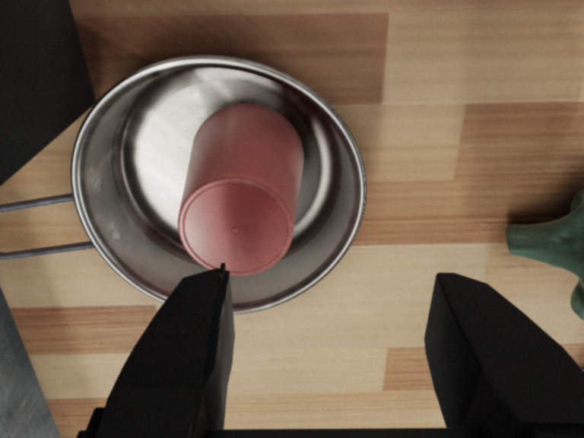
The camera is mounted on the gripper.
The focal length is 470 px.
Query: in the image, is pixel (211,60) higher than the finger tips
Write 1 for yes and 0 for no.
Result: 1
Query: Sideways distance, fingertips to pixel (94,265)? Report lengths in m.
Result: 0.095 meters left
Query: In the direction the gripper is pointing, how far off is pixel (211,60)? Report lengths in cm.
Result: About 4.5 centimeters
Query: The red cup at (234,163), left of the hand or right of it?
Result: Left
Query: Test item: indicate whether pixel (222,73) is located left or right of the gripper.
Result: Left
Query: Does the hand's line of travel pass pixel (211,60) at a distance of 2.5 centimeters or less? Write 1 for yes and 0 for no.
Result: 0
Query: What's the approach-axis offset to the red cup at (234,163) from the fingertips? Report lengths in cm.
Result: About 2.7 centimeters
